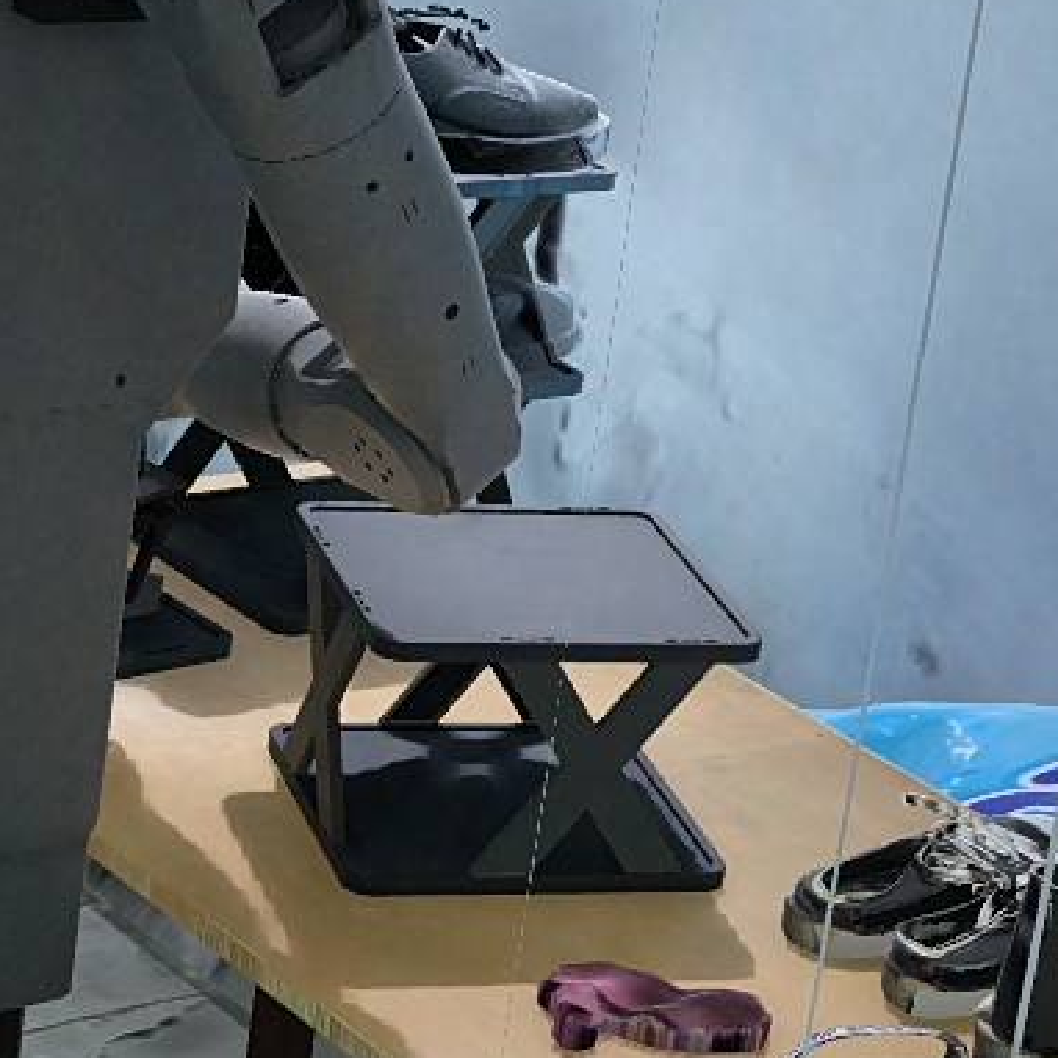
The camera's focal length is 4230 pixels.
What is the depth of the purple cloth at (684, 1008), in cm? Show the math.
Real size ≈ 13.9 cm
Opposite edges: (540, 1005), (763, 1010)
Size in the image = √((763 - 540)² + (1010 - 1005)²) = 223 px
Depth = focal length · real size / size in the image = 4230 · 13.9 / 223 = 263.7 cm
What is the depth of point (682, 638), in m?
2.779
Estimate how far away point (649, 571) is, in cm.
288.8
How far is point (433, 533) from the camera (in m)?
2.900
